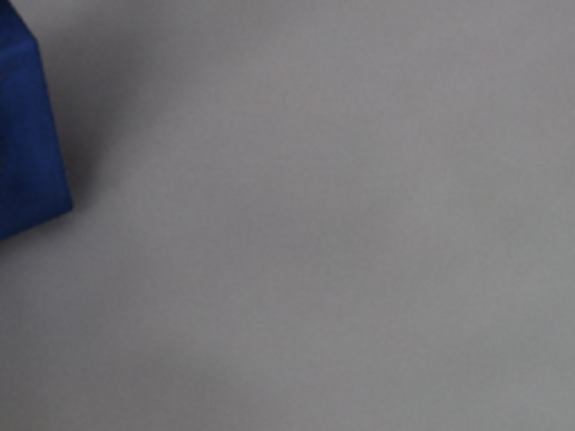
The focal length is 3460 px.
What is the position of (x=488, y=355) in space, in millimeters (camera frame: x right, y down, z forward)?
(44, 31, 762)

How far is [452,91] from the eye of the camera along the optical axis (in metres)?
0.825

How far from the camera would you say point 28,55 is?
0.773 metres

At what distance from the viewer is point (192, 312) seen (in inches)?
30.78

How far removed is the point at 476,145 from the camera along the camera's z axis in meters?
0.811

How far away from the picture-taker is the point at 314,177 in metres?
0.809

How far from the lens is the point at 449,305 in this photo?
774 mm

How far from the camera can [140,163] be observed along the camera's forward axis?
2.688 ft

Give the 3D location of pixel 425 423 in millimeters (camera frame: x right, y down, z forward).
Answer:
(30, 45, 750)

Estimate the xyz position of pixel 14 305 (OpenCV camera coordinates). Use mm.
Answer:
(-62, 21, 790)

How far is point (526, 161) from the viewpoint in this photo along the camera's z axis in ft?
2.641

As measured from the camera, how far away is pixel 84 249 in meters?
0.801
